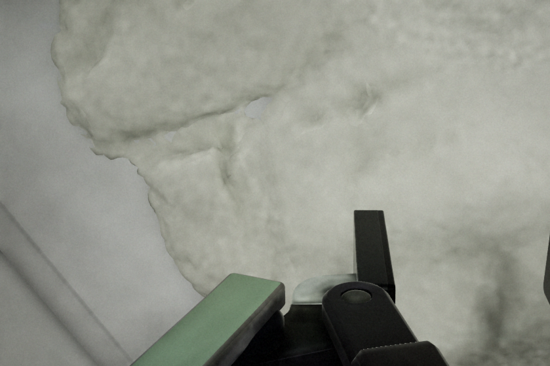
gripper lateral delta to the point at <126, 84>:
left by 91 millimetres
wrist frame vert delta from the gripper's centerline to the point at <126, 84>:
up by 23 millimetres
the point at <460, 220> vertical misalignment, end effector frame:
down by 11 millimetres
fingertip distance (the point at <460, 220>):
40 millimetres
